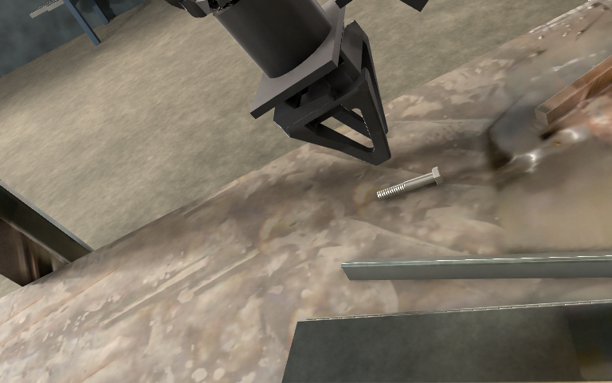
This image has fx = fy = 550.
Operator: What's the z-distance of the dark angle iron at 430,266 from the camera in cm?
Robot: 37 cm
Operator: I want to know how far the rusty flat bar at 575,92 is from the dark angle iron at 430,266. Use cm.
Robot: 20 cm
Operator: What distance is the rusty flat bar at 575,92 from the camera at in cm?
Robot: 44 cm
